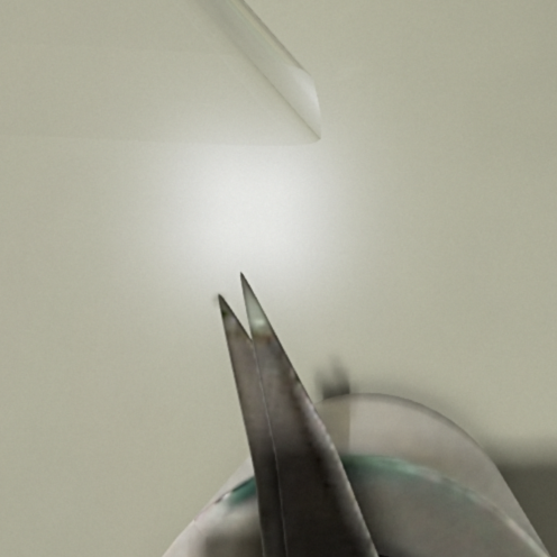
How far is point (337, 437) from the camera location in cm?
17.2

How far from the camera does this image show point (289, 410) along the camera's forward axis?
0.141m

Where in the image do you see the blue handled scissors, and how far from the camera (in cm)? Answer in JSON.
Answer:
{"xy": [308, 508], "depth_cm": 13.9}

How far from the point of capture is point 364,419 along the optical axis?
19.4 centimetres

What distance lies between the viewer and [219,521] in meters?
0.151

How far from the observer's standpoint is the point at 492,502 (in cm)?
14.8

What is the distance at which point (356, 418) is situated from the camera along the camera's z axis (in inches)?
7.73

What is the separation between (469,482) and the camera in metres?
0.154

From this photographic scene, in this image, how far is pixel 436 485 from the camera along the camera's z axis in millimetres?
144
